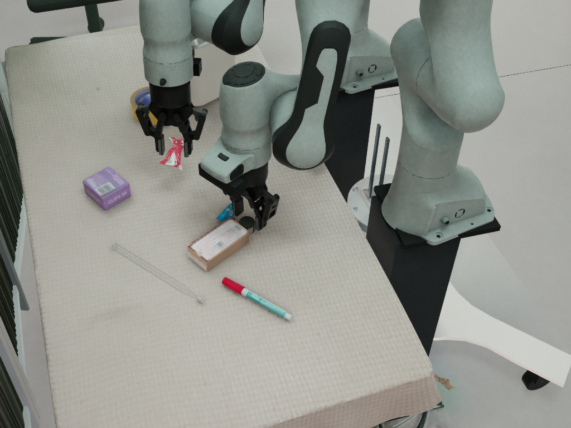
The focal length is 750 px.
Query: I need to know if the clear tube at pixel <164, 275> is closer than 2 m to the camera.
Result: Yes
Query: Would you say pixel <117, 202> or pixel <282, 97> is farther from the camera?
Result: Pixel <117, 202>
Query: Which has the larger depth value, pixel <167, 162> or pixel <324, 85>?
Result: Pixel <167, 162>
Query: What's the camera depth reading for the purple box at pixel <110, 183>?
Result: 1.50 m
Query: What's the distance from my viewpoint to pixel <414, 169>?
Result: 1.36 m
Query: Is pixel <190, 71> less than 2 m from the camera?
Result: Yes
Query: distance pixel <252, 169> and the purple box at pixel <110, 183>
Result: 0.35 m
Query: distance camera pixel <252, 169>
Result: 1.31 m
